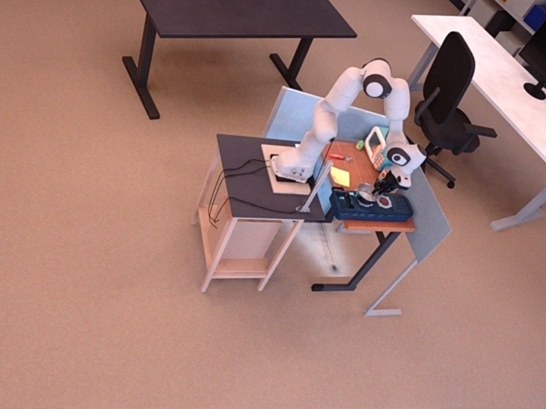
What's the distance from my viewpoint to the yellow folded cloth at pixel <338, 175> (m)?
around 2.76 metres
Can you tell if the spot at pixel <512, 337> is more than 7 metres away from the camera? (Y/N)
N
How far into the scene is the spot at pixel <154, 122>, counting from the camera (m)?
around 3.61 metres
